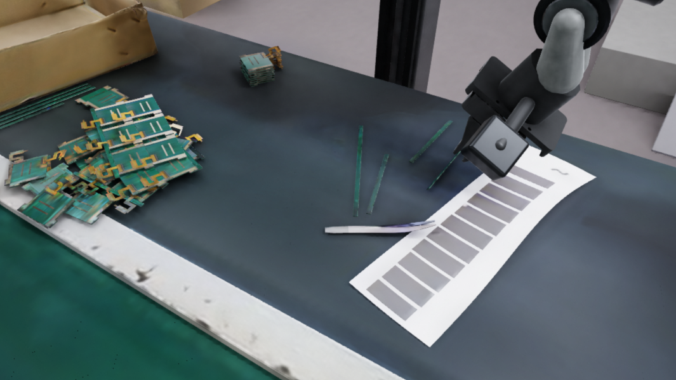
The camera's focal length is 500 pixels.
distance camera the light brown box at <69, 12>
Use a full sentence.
From the lens, the light brown box at <69, 12> is about 0.906 m away.
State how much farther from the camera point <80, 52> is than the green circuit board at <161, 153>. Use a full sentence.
From the viewpoint, point <80, 52> is farther than the green circuit board at <161, 153> by approximately 0.117 m.
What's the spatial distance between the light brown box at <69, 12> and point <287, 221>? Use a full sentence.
Taking depth into account, the light brown box at <69, 12> and point <287, 221> are 0.681 m apart.
